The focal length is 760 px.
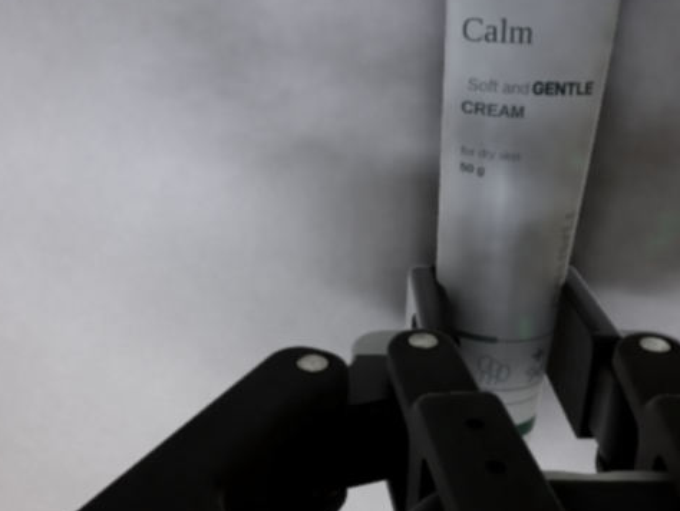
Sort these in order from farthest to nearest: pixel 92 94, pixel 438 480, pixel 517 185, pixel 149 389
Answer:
pixel 149 389 → pixel 92 94 → pixel 517 185 → pixel 438 480

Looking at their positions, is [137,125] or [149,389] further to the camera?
[149,389]

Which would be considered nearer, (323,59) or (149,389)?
(323,59)

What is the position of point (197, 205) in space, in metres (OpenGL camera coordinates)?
(-0.032, 0.011, -0.171)

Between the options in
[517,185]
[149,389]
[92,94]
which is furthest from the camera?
[149,389]

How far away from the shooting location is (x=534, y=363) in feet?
0.513

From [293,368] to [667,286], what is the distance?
10.4cm

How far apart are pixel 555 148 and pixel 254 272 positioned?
0.074 metres

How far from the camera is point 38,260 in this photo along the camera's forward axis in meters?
0.176

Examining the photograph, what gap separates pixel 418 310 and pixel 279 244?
4.2 centimetres

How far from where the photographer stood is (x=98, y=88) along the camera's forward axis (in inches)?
6.36

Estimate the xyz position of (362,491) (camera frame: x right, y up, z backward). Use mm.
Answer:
(6, -63, -199)

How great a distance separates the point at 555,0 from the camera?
0.136 metres

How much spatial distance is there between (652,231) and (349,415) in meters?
0.094

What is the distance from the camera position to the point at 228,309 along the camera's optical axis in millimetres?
180

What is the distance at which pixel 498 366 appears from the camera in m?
0.154

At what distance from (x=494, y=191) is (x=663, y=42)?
0.052 metres

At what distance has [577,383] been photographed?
0.142 metres

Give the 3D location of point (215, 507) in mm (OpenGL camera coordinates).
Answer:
(-15, -30, -89)

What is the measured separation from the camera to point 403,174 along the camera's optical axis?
168 millimetres

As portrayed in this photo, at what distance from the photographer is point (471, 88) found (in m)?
0.139

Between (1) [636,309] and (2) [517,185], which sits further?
(1) [636,309]

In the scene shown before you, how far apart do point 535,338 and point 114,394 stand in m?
0.104
